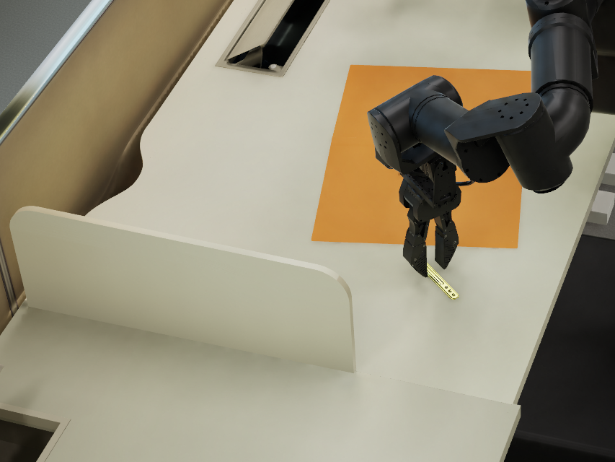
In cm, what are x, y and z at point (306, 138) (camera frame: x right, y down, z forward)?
(-0.1, -16.4, 303.9)

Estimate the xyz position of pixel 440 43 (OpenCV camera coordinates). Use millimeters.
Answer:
(253, -356, 3233)

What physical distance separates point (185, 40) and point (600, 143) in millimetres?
829

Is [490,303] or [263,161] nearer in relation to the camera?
[490,303]

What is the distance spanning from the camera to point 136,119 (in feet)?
10.204

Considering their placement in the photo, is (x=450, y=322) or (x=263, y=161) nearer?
(x=450, y=322)

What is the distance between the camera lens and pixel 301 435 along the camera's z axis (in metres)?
2.505

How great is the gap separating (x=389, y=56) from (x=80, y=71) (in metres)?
0.644

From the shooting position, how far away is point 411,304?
2.699 meters

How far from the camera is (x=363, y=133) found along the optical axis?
9.962 ft

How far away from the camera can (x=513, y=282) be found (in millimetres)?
2720

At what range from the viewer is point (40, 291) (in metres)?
2.722

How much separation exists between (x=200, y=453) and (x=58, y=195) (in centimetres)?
59.6

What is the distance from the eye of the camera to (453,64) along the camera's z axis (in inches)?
125.15

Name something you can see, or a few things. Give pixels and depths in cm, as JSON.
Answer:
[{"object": "cable grommet tray", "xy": [255, 65], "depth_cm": 322.0}, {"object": "cable hatch lid", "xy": [277, 12], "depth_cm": 327.2}]

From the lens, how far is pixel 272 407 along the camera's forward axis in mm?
2552

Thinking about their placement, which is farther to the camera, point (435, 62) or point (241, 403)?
point (435, 62)

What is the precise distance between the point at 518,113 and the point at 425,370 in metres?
0.521
